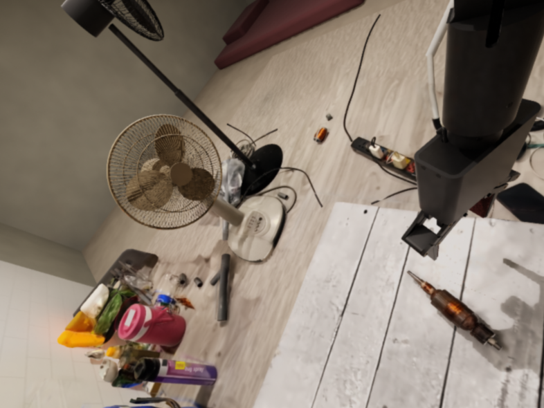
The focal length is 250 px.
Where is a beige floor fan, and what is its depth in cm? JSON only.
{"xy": [265, 227], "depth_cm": 111.7}
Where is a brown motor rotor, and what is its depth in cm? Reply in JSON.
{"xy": [450, 304], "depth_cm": 37.9}
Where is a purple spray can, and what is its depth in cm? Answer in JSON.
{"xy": [185, 372], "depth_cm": 81.3}
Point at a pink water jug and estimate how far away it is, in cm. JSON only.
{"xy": [153, 319], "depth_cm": 101.3}
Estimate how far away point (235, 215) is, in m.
1.201
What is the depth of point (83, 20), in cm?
83.1
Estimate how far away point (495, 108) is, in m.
0.167
